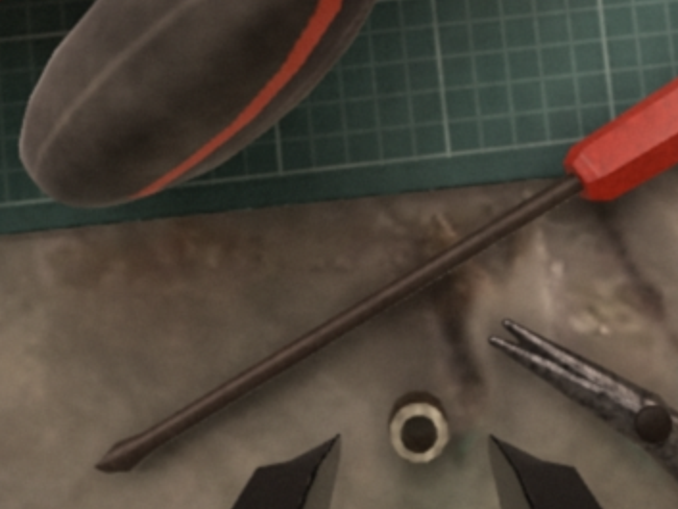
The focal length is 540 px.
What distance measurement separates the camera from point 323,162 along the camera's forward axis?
169 mm

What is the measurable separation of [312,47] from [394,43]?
8.2 cm

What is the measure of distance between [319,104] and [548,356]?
4.10 inches

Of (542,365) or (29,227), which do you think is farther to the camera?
(29,227)

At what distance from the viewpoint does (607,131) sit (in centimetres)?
14.2

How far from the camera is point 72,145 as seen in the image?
0.109 meters

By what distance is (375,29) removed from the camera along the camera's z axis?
167 mm

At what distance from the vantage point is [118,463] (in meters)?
0.170

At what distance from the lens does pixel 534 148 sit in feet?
0.524

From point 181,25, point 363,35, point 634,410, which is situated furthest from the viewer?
point 363,35

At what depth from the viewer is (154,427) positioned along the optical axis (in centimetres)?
17.1

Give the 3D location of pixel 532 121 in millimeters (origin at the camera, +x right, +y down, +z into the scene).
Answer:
(62, -42, 160)

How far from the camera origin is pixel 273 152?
0.171 m

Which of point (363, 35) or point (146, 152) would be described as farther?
point (363, 35)

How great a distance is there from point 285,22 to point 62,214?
0.404 ft

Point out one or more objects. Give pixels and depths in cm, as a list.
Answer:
- orange handled pliers (669, 438): 14.4 cm
- metal collet nut (438, 442): 15.4 cm

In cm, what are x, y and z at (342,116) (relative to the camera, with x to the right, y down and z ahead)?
(0.2, -4.4, 16.8)

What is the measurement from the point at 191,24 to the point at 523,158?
0.110m
